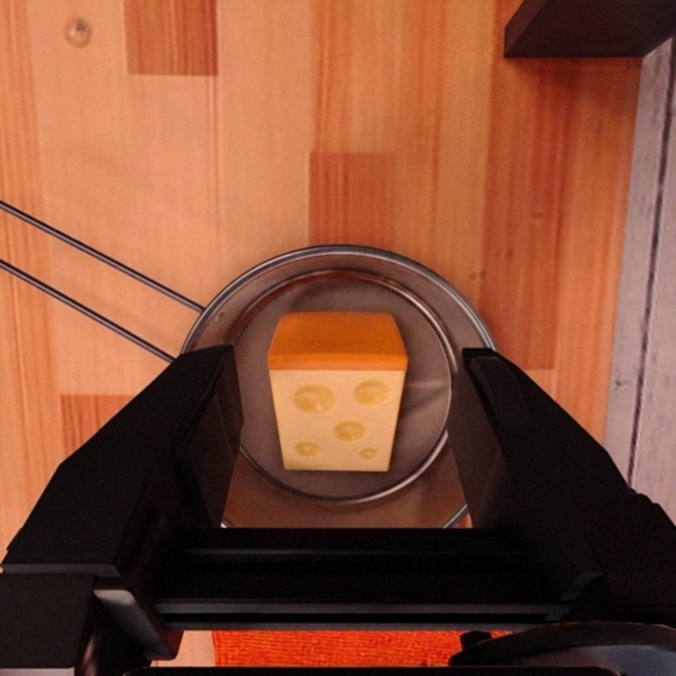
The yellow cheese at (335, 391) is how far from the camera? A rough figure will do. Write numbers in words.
eleven centimetres

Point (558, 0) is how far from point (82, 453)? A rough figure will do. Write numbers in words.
fifteen centimetres

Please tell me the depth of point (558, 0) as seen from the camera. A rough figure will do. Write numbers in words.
ten centimetres

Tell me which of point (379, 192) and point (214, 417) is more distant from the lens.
point (379, 192)

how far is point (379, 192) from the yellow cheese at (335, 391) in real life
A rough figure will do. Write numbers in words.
seven centimetres

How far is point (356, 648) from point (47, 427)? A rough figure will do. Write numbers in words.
fourteen centimetres

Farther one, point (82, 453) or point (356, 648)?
point (356, 648)

